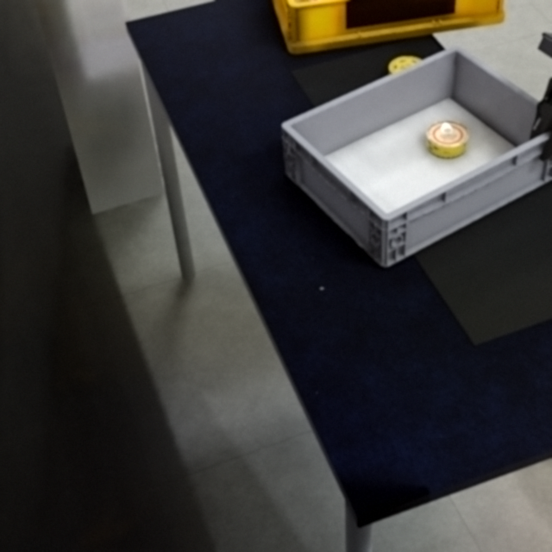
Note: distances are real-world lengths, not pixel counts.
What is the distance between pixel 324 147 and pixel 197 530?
2.976ft

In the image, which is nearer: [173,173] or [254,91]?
[254,91]

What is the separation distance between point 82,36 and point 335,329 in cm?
130.2

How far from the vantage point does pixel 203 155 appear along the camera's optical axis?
69.96 inches

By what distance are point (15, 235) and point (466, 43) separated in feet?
5.39

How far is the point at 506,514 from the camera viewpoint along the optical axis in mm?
2078

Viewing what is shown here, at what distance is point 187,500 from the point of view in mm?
2146

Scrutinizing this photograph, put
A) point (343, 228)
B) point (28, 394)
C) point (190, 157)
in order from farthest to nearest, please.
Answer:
point (28, 394), point (190, 157), point (343, 228)

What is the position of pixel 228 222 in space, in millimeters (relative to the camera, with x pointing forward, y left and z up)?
(1649, 81, 91)

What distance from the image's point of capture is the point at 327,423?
1.36 m

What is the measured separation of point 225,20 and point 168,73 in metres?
0.22

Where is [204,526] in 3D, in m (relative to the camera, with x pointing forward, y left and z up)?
(2.100, 0.156, -0.548)

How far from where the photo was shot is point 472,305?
4.880ft

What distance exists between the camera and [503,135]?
175.6 cm

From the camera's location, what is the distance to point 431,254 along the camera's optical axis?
156.8cm

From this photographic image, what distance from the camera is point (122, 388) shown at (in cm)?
237.1

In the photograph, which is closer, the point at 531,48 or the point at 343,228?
the point at 343,228
